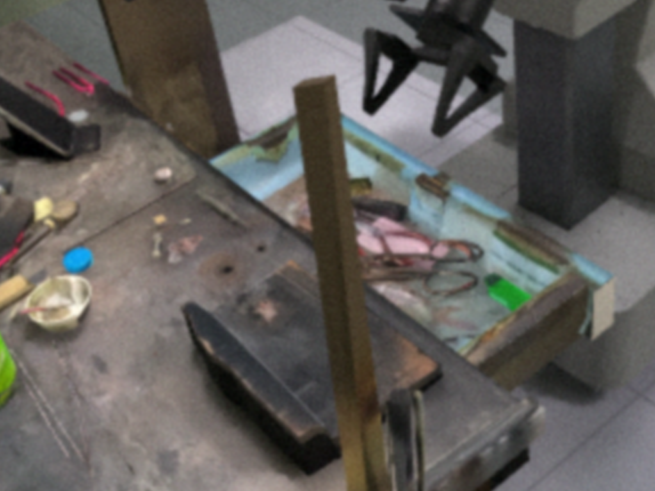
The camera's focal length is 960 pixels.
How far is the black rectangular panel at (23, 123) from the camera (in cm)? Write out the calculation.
Actual size: about 7.7 cm
Edges: (10, 150), (36, 100)
Size in pixels = sqrt((36 - 10)^2 + (150 - 100)^2) = 56 px
Distance from the camera = focal length * actual size / size in pixels = 960 * 7.7 / 56 = 132.0 cm
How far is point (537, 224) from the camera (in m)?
1.710
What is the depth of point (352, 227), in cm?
57.5
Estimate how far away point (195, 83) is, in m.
1.637
